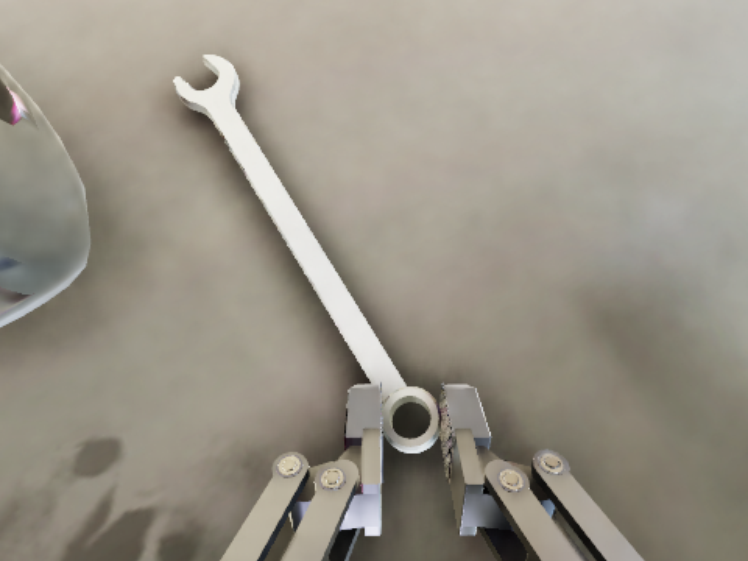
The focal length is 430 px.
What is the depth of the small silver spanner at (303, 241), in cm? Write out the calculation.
True size: about 13.4 cm
Edge pixels: (210, 88), (428, 448)
Apparent size = sqrt((428 - 210)^2 + (448 - 88)^2) = 421 px
Distance from the camera = focal length * true size / apparent size = 430 * 13.4 / 421 = 13.7 cm
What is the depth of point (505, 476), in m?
0.089
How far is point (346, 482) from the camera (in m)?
0.088
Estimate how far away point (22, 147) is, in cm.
10.1
